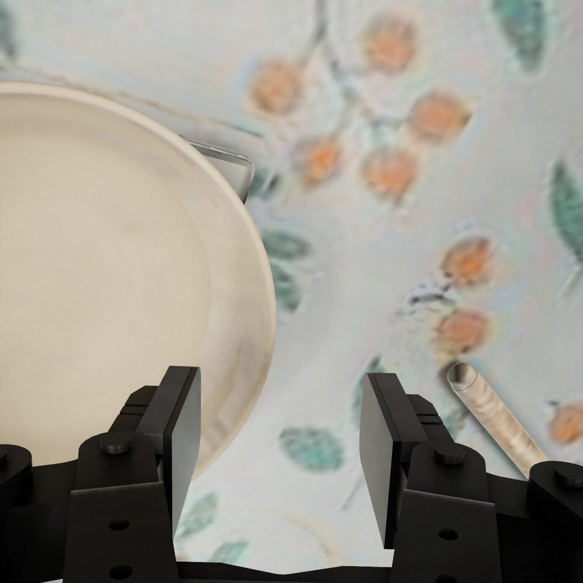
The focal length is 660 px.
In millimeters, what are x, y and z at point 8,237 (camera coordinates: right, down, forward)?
(-85, -16, 201)

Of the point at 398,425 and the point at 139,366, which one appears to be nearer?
the point at 398,425

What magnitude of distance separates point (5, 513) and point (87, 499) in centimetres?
2.4

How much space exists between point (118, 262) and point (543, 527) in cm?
15.0

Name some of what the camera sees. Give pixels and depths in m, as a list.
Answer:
- beige cylinder (520,448): 0.285 m

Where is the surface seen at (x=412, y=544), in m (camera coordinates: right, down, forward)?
(0.014, 0.030, 0.079)

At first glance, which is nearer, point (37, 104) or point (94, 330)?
point (37, 104)

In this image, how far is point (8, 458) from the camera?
0.10 meters

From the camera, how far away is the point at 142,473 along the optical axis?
10.2cm

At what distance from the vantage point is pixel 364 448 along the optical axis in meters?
0.15

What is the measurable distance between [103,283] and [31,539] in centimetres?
11.8

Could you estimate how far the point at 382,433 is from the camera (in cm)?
12.9

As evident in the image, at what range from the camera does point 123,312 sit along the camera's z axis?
21.5 cm

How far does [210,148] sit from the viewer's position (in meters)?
0.21

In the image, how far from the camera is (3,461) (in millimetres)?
103

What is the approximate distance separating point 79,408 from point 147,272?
0.159 feet

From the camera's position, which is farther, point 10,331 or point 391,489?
point 10,331

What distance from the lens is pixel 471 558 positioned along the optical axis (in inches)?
3.03
